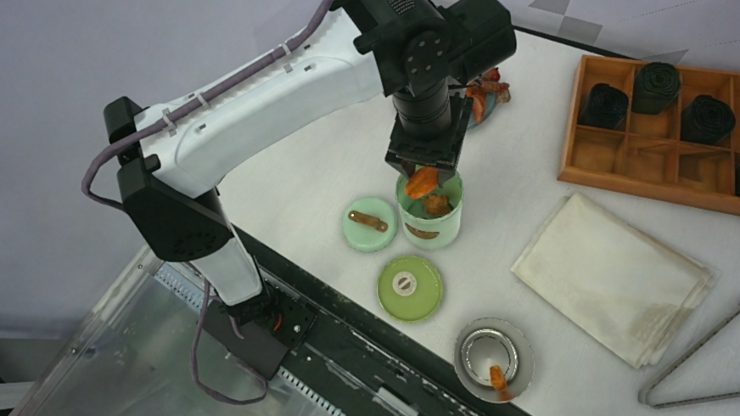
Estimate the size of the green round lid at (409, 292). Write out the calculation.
Actual span ≈ 11.7 cm
Edges: (409, 255), (409, 323)
Apparent span = 323 - 255 = 68 px
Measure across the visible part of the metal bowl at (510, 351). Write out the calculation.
Actual span ≈ 11.6 cm
Edges: (466, 387), (521, 332)
Apparent span = √((521 - 466)² + (387 - 332)²) = 78 px
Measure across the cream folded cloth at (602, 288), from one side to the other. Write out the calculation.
Actual span ≈ 19.7 cm
Edges: (577, 324), (644, 231)
Apparent span = √((644 - 577)² + (324 - 231)²) = 115 px
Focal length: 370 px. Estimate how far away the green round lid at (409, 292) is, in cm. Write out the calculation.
Depth = focal length × actual span / apparent span = 370 × 11.7 / 68 = 63.7 cm
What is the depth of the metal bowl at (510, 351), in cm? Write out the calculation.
Depth = focal length × actual span / apparent span = 370 × 11.6 / 78 = 55.0 cm
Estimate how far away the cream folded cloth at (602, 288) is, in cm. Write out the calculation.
Depth = focal length × actual span / apparent span = 370 × 19.7 / 115 = 63.4 cm
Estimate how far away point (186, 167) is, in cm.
26.7
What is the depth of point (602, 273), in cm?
60.5
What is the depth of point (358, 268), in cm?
68.6
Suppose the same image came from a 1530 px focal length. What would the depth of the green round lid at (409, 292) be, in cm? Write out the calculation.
Depth = focal length × actual span / apparent span = 1530 × 11.7 / 68 = 263.2 cm
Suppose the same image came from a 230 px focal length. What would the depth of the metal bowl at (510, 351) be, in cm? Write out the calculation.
Depth = focal length × actual span / apparent span = 230 × 11.6 / 78 = 34.2 cm
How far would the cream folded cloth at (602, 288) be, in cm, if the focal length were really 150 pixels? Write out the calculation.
Depth = focal length × actual span / apparent span = 150 × 19.7 / 115 = 25.7 cm
